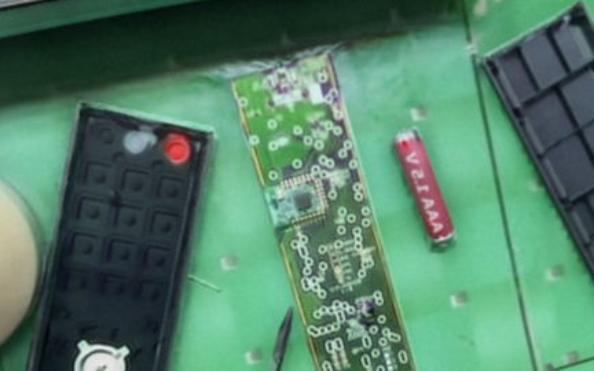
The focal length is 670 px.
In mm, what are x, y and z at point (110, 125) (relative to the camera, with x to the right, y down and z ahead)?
(-61, -19, 234)

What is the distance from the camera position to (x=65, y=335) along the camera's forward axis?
0.765 ft

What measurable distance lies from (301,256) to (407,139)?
0.184 ft

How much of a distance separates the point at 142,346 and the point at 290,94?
0.102 m

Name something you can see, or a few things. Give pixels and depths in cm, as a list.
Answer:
- green remote circuit board (303,161): 24.1 cm

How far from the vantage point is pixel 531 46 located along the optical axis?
24.8cm

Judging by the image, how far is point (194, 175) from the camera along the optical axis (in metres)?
0.239

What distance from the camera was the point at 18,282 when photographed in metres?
0.212

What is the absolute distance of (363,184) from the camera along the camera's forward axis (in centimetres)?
24.4

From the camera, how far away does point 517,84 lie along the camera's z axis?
247 mm

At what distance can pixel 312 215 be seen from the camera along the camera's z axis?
0.241m

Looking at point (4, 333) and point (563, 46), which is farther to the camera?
point (563, 46)

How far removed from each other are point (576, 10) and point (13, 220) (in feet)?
0.679

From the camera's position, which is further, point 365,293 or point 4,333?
point 365,293

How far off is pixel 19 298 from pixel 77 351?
31mm

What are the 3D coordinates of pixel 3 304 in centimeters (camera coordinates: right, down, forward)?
(-8.7, 3.6, 20.7)

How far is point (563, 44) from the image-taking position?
249mm
